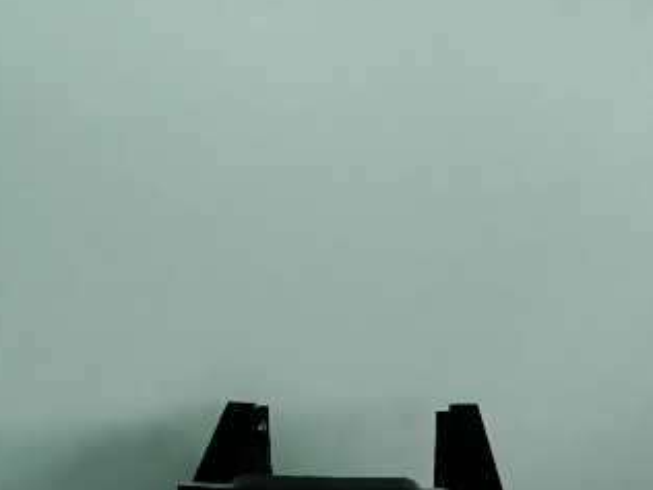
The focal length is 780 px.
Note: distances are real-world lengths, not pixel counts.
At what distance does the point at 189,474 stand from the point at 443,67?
0.457 ft

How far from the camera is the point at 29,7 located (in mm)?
172

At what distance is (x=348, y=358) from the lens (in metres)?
0.23

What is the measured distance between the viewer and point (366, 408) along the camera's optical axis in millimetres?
231

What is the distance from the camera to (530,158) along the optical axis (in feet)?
0.82

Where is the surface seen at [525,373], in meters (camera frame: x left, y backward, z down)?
(-0.068, -0.261, 0.045)

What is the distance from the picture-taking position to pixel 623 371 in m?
0.29

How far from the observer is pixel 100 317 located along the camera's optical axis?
190 mm

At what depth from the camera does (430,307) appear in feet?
0.78

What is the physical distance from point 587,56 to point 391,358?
126 millimetres

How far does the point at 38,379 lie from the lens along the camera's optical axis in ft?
0.60

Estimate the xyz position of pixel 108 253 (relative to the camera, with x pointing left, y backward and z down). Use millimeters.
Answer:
(54, -189, 3)

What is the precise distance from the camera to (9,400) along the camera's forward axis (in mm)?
181

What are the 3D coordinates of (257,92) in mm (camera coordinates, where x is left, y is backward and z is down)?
(18, -203, -40)
